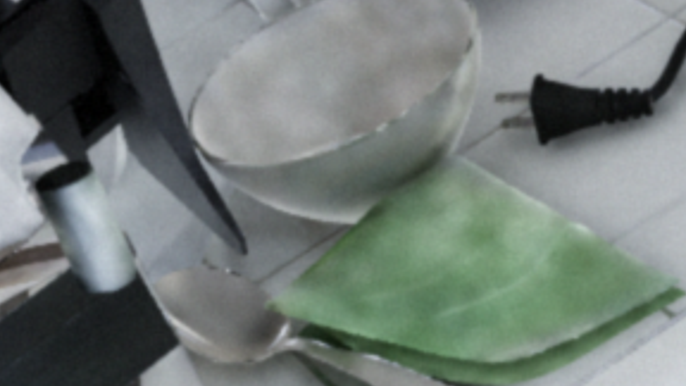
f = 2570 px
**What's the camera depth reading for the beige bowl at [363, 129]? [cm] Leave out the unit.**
109.7

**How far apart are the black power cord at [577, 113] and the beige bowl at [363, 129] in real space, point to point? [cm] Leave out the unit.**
10.3

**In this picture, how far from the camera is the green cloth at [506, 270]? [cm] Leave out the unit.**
96.5

